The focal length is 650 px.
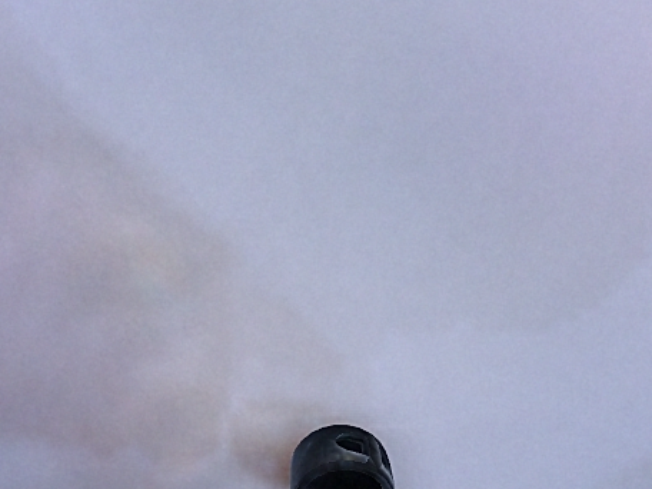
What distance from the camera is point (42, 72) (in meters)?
0.084

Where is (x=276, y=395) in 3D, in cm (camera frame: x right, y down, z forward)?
(-0.8, 2.4, 10.3)

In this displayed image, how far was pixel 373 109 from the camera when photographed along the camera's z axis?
0.290 feet

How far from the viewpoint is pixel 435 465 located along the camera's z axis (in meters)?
0.109

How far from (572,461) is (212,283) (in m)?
0.068

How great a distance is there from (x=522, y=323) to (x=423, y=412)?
2.1cm

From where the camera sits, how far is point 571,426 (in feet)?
0.353

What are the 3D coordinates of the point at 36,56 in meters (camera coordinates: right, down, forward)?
(-0.037, -0.024, 0.083)

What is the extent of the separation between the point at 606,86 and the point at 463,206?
0.077 feet

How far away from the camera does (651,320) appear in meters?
0.101

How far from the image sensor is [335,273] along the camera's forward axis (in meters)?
0.095

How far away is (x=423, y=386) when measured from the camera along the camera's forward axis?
10.3 cm

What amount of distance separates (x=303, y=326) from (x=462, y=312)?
0.079 ft

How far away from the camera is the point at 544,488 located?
0.112 m
